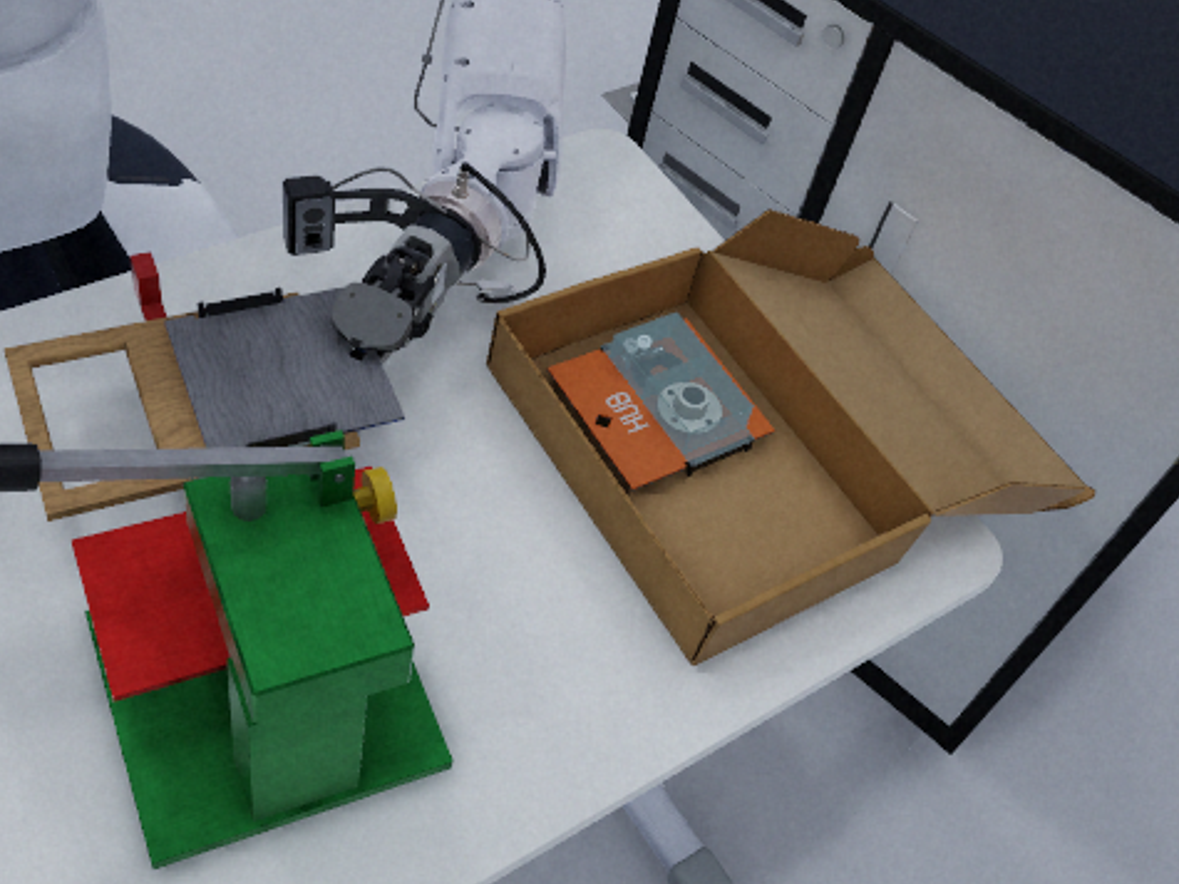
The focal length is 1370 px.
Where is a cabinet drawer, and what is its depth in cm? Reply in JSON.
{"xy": [701, 80], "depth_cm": 144.8}
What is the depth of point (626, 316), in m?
1.20
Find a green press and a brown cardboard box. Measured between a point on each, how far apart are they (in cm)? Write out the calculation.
Green press: at (237, 654), depth ≈ 76.4 cm
Brown cardboard box: at (817, 495), depth ≈ 112.1 cm
Gap in the image plane ≈ 39.0 cm
Depth gap = 112.1 - 76.4 = 35.7 cm
Straight-line distance = sqrt(gap in the image plane^2 + depth gap^2) = sqrt(39.0^2 + 35.7^2) = 52.9 cm
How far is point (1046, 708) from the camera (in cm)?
182.5
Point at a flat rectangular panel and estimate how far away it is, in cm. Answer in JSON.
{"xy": [239, 351], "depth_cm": 101.9}
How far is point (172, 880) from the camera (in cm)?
85.7
